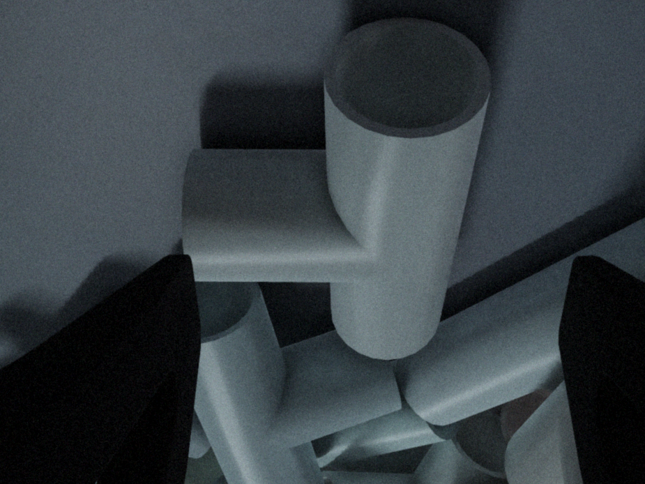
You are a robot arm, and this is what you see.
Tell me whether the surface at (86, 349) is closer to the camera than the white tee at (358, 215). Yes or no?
Yes
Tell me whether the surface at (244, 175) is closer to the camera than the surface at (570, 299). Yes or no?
No
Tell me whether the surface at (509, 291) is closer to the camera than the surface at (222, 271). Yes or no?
No
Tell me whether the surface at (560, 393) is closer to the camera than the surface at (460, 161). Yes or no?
No
